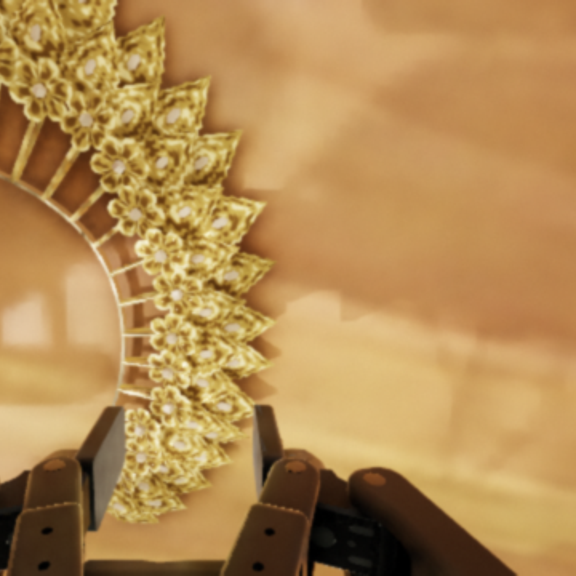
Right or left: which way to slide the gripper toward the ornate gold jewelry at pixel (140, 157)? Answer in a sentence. I'm going with left.
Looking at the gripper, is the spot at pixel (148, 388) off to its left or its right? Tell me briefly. Left!
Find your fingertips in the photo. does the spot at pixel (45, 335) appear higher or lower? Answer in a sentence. In the photo, the spot at pixel (45, 335) appears higher than the fingertips.
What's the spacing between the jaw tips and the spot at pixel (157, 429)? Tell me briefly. Around 0.068m to the spot at pixel (157, 429).
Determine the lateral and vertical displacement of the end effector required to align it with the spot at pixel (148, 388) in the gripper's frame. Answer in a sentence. Shift 0.027m to the left and 0.013m down.
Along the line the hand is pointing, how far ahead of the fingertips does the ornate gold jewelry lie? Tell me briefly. 0.055m from the fingertips.
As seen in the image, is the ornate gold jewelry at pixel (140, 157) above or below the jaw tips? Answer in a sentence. The ornate gold jewelry at pixel (140, 157) appears above the jaw tips in the image.
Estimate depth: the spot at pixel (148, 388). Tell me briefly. Approximately 0.235m.
